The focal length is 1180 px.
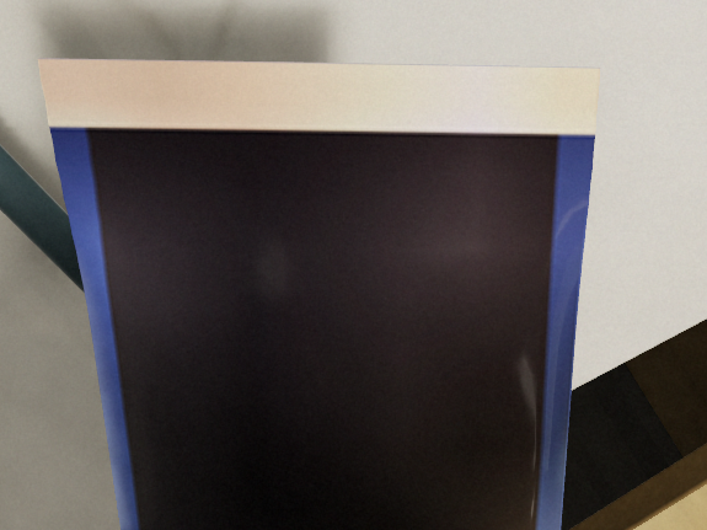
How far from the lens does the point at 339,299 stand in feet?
0.38

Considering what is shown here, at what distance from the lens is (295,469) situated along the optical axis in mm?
122

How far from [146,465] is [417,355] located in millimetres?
32

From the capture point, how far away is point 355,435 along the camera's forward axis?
121 mm

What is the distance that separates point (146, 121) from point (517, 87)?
0.03 meters

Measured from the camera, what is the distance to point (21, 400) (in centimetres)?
25.6

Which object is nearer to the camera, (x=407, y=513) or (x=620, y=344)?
(x=407, y=513)

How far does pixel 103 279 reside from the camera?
11.7 centimetres

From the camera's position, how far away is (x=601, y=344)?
24.5 cm

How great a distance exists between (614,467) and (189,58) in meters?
1.17

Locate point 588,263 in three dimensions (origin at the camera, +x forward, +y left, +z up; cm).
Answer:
(23.8, -4.8, 0.0)

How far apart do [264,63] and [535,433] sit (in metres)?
0.05

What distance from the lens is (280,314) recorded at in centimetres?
11.5

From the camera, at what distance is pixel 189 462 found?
0.404 ft

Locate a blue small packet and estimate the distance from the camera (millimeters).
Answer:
(417,315), 115 millimeters

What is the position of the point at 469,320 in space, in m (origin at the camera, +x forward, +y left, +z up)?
(0.115, -0.011, -0.005)

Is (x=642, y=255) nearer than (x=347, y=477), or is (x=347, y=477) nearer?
(x=347, y=477)
